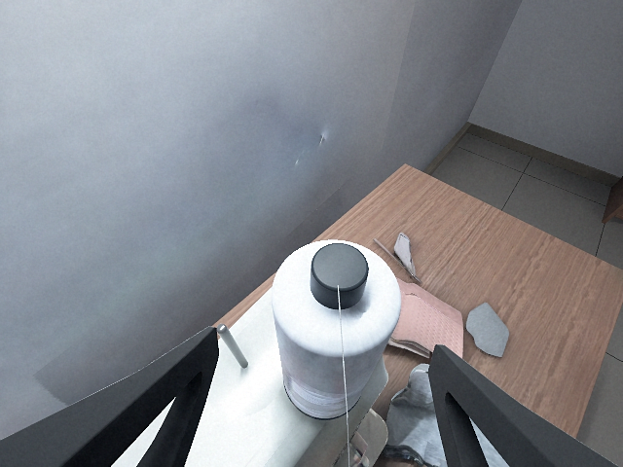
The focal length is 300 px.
Q: In this picture, how far from the camera is point (262, 383) (cm)?
A: 18.5 cm
Q: How far across, left or right, is point (292, 255) from the jaws (cm)?
A: Left: 1.2 cm
Q: Relative to my gripper, is point (256, 430) on the left or the right?
A: Left
Q: Give me the in-plane correction for aiming the gripper at point (262, 383). (Unit: cm)
A: Left: 3.7 cm, down: 7.8 cm
Q: Does the robot need to move its hand up or down, as its camera sees things, to point at point (256, 430)?
A: Down
Q: I want to know how far point (292, 255) is from the camera. (Unit: cm)
A: 11.3 cm
Q: Robot self-check: advance 1.1 cm in gripper direction; still short of point (256, 430)?
A: Yes
Q: My hand camera: how far up or down to point (292, 255) from my aim (cm)?
A: Up: 2.9 cm
